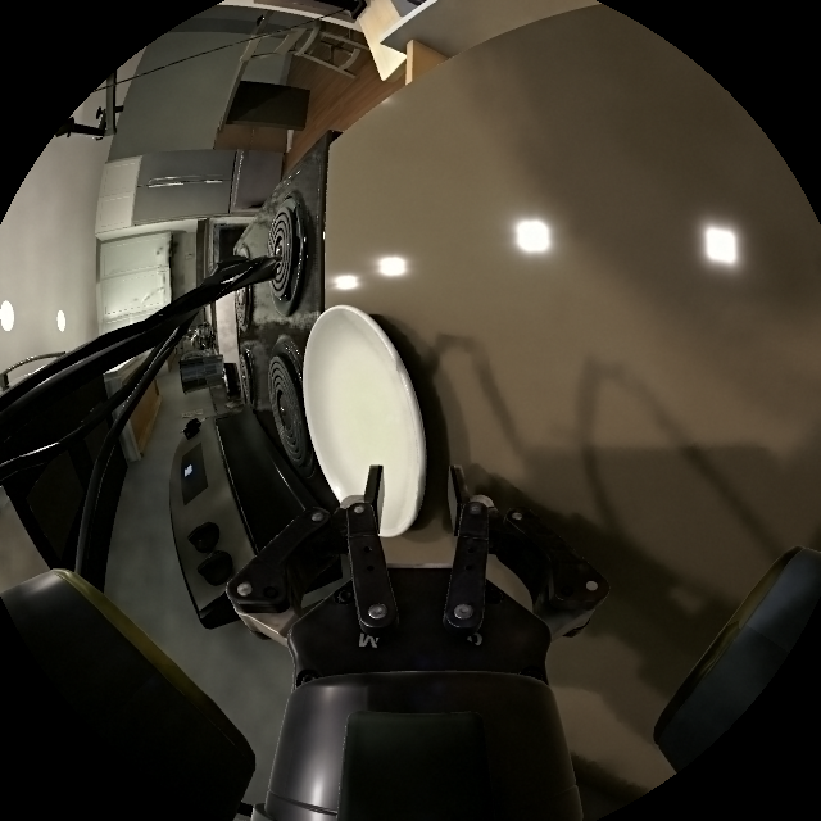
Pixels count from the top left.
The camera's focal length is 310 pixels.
(1) On which side, left or right, of the fingers is the stove knob near (x=214, y=563)?
Solution: left
(2) Say whether the spot at pixel (x=357, y=423) is left of the gripper. Return a boolean.
Solution: True
(3) how much distance between gripper fingers and the white plate near (x=370, y=386)
Measure in centimeters. Just the number.
Solution: 10.7
(4) Relative to the gripper's current aim, how far over and up or down is the spot at pixel (x=354, y=479) in centimeters? Just the number. Count right and up as positive.
Solution: (-6.0, -7.7)
(5) Does the end effector have to travel left to line up with the spot at pixel (x=367, y=358)? Return a boolean.
Solution: True
